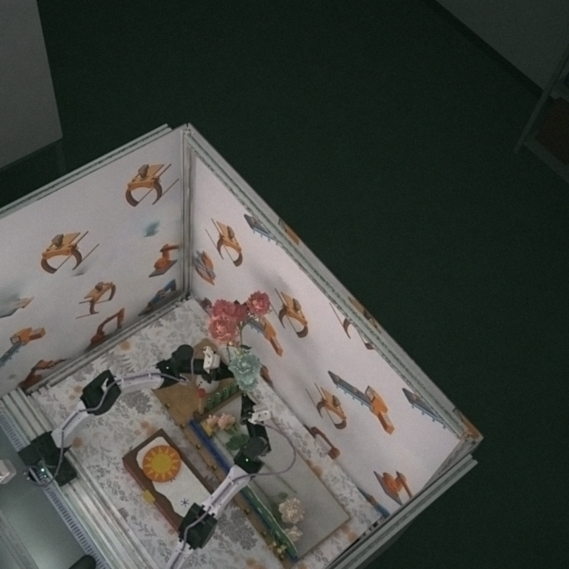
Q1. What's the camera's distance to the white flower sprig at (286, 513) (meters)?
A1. 2.77 m

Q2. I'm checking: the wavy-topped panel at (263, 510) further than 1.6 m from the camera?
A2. yep

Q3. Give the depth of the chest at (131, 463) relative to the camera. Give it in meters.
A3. 2.80 m

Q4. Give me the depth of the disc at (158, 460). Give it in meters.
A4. 2.80 m

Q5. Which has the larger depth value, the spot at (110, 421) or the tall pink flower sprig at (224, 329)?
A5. the spot at (110, 421)

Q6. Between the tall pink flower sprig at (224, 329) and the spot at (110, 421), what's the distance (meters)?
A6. 0.78 m

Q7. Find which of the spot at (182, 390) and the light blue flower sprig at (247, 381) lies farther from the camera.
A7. the spot at (182, 390)

